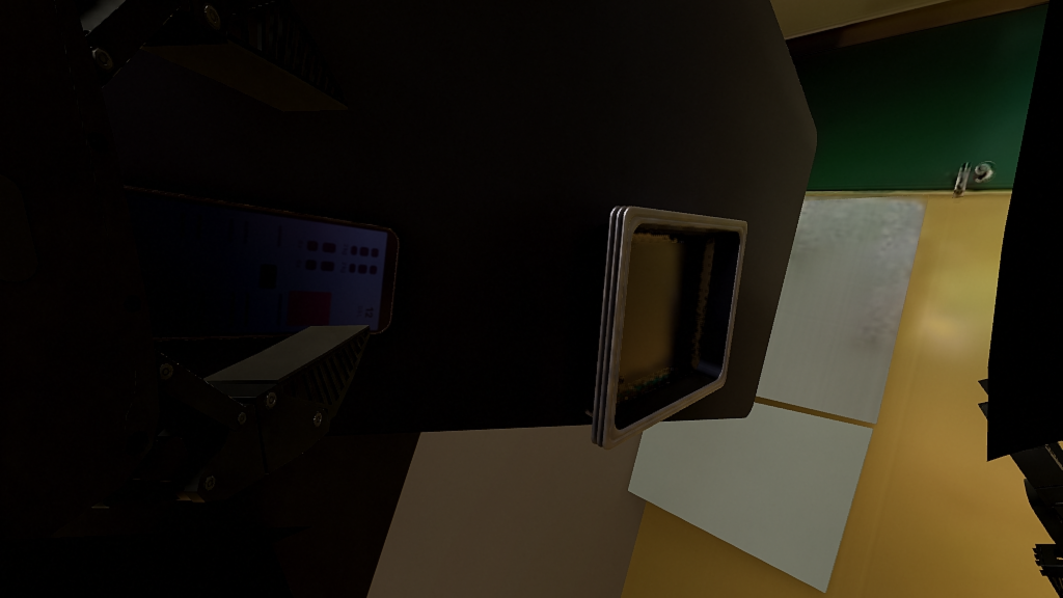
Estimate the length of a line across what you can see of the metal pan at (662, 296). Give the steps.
Physical size ≈ 25.9 cm
Edges: (659, 421), (686, 212)
Apparent size = √((686 - 659)² + (421 - 212)²) = 211 px
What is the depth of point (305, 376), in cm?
13.8
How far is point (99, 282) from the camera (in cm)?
6.1
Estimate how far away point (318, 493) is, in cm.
66.9
